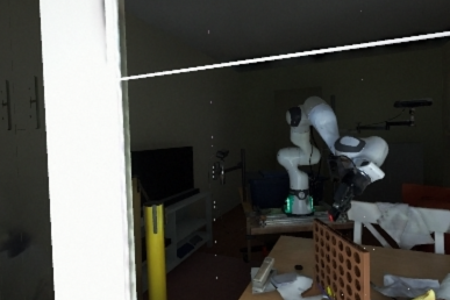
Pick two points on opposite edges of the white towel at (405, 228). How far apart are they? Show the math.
True size ≈ 18.3 cm
Edge pixels: (402, 203), (407, 245)
Size in pixels = √((407 − 402)² + (245 − 203)²) = 42 px
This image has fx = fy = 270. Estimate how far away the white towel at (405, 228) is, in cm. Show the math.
Depth = focal length × true size / size in pixels = 270 × 18.3 / 42 = 117.6 cm
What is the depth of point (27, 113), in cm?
167.9
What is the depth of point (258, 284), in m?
0.868
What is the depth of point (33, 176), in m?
1.703
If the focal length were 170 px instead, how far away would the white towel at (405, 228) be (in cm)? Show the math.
Depth = focal length × true size / size in pixels = 170 × 18.3 / 42 = 74.1 cm
